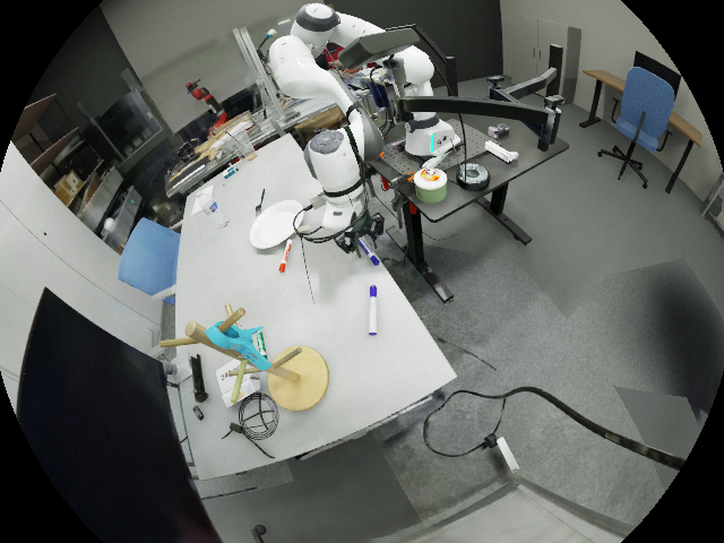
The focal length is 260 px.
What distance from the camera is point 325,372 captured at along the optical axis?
0.560 meters

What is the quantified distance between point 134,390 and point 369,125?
769mm

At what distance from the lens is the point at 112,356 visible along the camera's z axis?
1.113 ft

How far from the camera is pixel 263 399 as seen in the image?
566 mm

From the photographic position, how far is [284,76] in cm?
46.3

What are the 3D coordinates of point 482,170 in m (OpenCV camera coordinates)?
(0.404, -0.340, 0.758)

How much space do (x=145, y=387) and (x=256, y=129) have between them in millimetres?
1660

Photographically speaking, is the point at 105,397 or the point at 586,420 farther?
the point at 105,397

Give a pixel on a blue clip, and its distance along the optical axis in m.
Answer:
(227,338), 0.320 m

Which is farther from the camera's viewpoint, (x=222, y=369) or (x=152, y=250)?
(x=152, y=250)

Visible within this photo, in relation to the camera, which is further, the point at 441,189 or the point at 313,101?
the point at 313,101

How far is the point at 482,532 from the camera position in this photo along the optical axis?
482 mm

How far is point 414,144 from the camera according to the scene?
0.839m

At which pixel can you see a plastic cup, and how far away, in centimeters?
[242,139], 117.6 centimeters

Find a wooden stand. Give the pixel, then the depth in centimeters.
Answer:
[302, 388], 55.0 centimeters

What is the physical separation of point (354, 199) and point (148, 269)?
1282 mm

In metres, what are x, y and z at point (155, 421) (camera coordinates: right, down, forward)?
(-0.432, 0.314, 0.353)

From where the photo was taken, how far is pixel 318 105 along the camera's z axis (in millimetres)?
1579

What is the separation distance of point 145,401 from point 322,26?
95.5 centimetres

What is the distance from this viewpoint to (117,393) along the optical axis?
0.298m

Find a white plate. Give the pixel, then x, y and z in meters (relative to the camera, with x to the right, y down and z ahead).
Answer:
[274, 233], at (-0.312, -0.135, 0.877)
